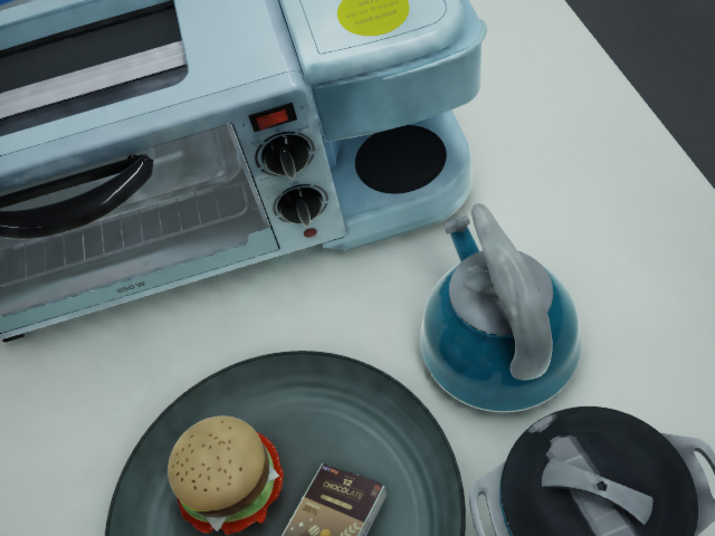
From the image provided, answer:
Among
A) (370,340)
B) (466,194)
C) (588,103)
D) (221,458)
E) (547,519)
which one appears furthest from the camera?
(588,103)

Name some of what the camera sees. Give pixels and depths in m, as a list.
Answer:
- toy burger (240, 465): 0.538 m
- teal toy kettle (447, 340): 0.584 m

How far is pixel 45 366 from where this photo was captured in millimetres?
690

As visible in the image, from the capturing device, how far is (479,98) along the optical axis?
796mm

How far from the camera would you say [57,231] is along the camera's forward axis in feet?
1.737

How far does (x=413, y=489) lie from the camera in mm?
574

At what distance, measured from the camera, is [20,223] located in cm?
52.7

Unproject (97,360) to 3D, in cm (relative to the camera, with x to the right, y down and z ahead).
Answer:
(-22.0, 7.8, 68.6)

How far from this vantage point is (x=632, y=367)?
612mm

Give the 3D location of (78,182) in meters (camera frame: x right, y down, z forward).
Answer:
(-0.190, -0.058, 0.552)

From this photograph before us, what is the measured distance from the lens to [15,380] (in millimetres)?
686

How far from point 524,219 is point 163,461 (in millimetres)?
359

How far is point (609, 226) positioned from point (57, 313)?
466 mm

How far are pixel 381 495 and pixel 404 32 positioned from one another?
317 mm

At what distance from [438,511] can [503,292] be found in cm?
16.1

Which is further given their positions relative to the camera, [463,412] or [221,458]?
[463,412]

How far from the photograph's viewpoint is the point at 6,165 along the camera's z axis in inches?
21.29

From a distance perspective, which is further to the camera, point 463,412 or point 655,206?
point 655,206
